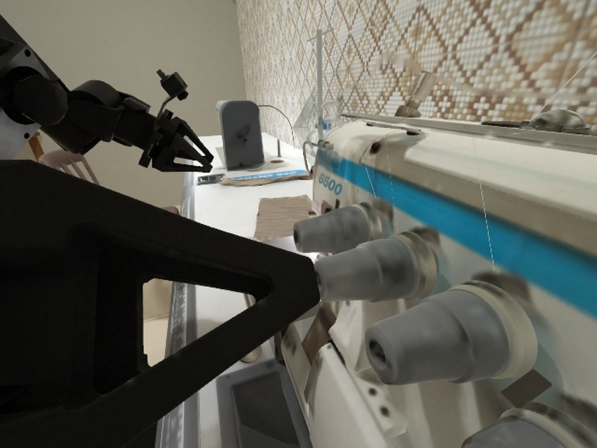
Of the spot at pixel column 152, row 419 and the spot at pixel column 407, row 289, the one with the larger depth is the spot at pixel column 407, row 289.
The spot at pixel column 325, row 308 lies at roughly 211 mm from the camera.
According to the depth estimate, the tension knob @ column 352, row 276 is 94 mm from the camera.
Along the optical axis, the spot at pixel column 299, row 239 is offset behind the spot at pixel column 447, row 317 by 52 mm.
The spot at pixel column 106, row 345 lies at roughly 95 mm from the camera.
